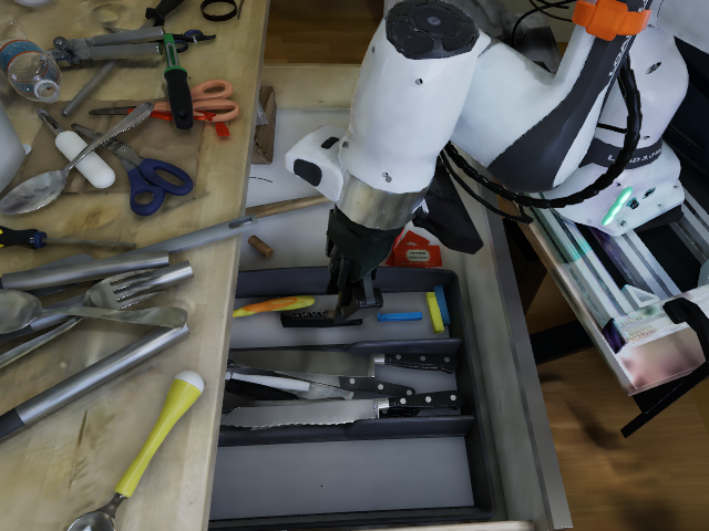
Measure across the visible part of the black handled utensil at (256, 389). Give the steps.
Real size ≈ 9.6 cm
Edges: (227, 384), (299, 398)
Apparent size = √((299 − 227)² + (398 − 384)²) = 73 px
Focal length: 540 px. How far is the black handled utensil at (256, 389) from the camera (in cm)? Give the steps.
Depth = focal length × real size / apparent size = 540 × 9.6 / 73 = 71.0 cm
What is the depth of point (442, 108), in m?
0.400
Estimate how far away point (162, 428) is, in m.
0.480
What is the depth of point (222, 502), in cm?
63.6
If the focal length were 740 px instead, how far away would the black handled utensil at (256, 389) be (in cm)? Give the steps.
Depth = focal length × real size / apparent size = 740 × 9.6 / 73 = 97.3 cm
